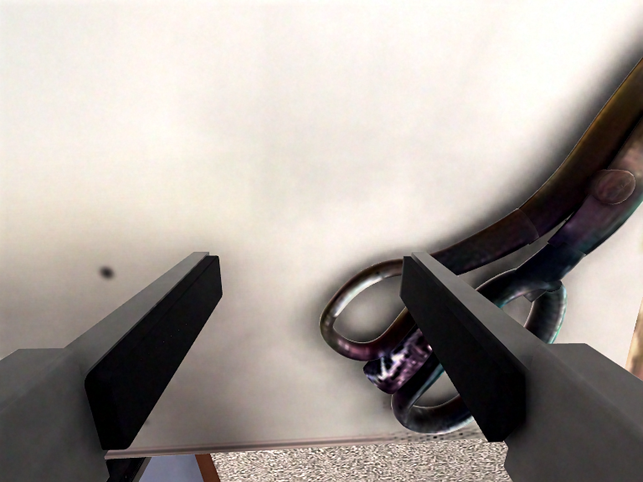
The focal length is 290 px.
Q: Is the scissors at pixel <610, 187> beyond where the jaws end up after a 3cm advance along their pointing direction?
A: Yes B: No
A: B
Q: I need the approach-axis distance from the fingertips to pixel <146, 147>.
A: 11cm B: 8cm C: 5cm D: 4cm
A: D
Q: What translation, sideways and vertical only, points the jaws at the scissors at pixel <610, 187>?
A: 10cm right, then 2cm up B: 10cm left, then 2cm down C: 10cm right, then 2cm down D: 10cm left, then 2cm up
A: A
Q: In this image, how far are the gripper's fingertips from pixel <215, 83>?
A: 11cm B: 7cm C: 3cm D: 5cm
A: B
Q: Distance of pixel <640, 21> from the gripper fingertips?
A: 30cm B: 6cm C: 14cm
A: C
Q: Point the gripper at pixel <146, 147>: going by the camera picture, up or down?
A: down B: up
A: B
